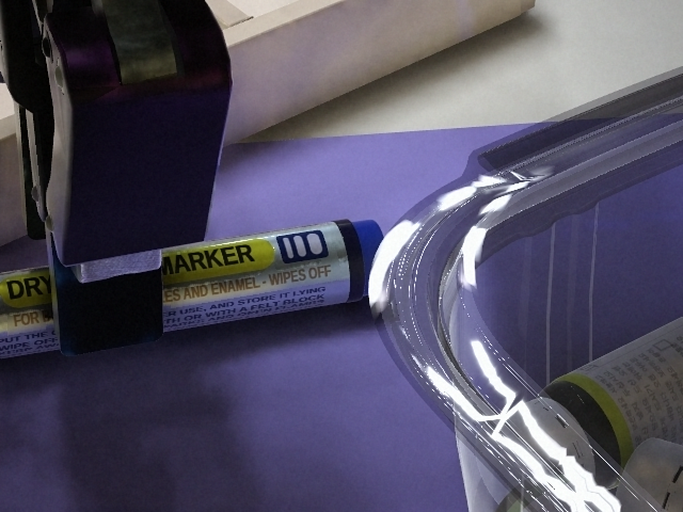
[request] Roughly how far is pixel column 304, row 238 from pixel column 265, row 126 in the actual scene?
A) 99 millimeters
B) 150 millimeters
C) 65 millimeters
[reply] C) 65 millimeters
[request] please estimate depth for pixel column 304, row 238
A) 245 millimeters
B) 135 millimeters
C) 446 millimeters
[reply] C) 446 millimeters
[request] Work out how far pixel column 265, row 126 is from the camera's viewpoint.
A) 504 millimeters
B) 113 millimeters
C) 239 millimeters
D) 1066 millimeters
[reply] A) 504 millimeters
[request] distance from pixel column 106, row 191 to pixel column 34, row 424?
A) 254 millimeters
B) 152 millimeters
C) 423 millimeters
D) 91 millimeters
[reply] D) 91 millimeters
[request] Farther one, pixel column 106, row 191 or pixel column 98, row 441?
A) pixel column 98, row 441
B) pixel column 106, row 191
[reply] A) pixel column 98, row 441
